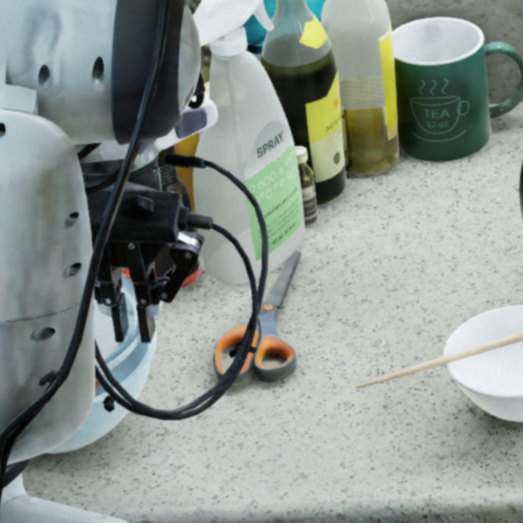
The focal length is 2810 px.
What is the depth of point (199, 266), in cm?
257.6
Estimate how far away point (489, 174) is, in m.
2.640
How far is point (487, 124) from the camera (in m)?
2.675
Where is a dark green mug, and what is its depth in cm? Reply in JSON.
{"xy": [459, 102], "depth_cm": 263.3}
